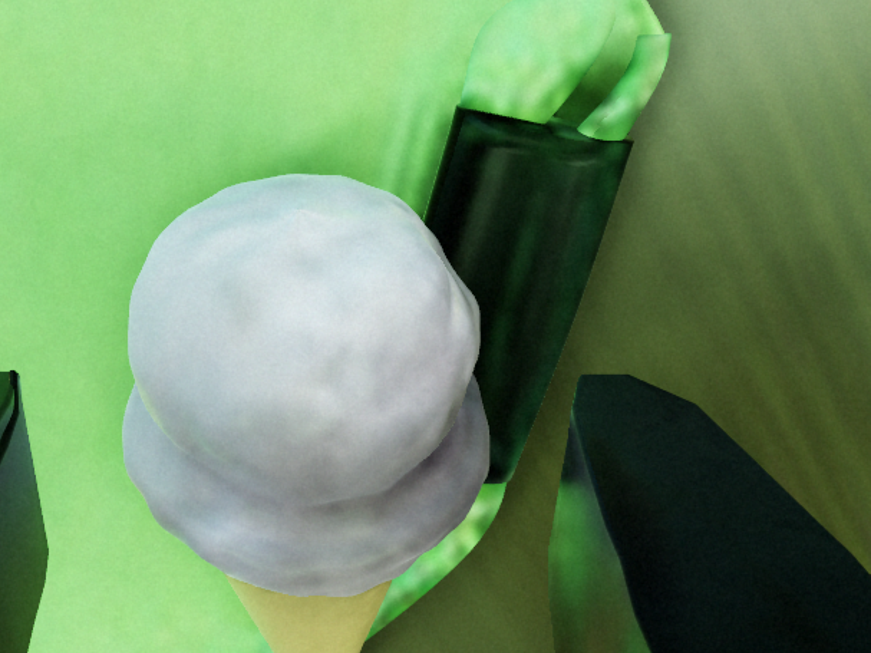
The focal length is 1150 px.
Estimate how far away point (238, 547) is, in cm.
11.3
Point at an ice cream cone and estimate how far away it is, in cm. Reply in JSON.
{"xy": [273, 381], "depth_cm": 10.1}
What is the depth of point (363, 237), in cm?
10.3
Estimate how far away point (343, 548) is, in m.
0.114
